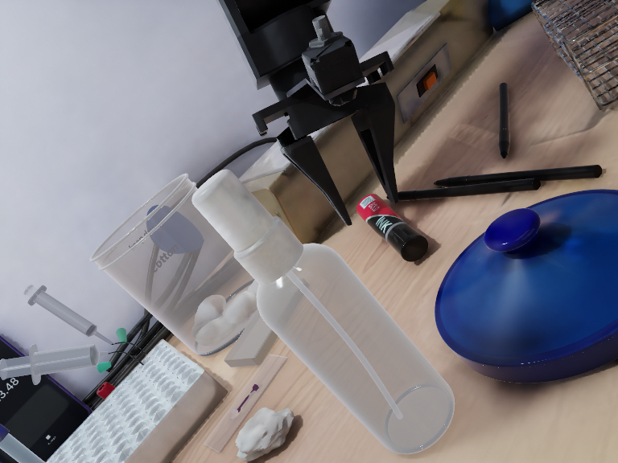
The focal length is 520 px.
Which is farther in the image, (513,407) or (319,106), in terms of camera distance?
(319,106)

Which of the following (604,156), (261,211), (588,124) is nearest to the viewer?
(261,211)

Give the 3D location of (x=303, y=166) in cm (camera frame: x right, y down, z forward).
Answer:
(-0.4, -4.5, 35.5)

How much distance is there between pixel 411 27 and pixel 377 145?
28.7 cm

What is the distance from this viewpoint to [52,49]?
0.581 meters

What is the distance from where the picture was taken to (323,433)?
27.9 centimetres

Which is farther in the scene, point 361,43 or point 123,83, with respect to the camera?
point 361,43

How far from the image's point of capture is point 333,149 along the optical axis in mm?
488

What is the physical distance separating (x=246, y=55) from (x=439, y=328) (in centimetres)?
21.5

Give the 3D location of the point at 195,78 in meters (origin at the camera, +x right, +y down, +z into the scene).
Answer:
(-0.147, -0.198, 0.667)

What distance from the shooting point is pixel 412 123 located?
572mm

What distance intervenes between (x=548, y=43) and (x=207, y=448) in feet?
1.545

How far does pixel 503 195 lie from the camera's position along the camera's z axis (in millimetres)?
344

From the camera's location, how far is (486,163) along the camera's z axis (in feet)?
1.296

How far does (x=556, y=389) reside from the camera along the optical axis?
0.207 meters

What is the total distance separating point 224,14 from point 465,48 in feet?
1.195

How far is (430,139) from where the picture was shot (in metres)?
0.511
